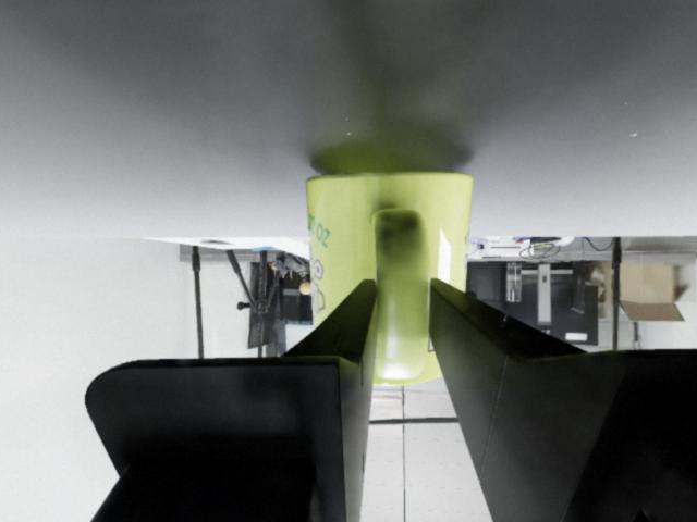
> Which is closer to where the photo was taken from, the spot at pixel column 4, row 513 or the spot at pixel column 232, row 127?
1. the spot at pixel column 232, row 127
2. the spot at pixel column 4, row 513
1. the spot at pixel column 232, row 127
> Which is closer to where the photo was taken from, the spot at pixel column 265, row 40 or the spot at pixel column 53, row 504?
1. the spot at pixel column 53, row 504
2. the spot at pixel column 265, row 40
2. the spot at pixel column 265, row 40
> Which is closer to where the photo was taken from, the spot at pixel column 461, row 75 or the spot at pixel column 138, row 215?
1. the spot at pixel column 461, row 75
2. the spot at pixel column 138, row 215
1. the spot at pixel column 461, row 75
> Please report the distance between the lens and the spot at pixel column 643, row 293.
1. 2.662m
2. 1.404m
2. 1.404m
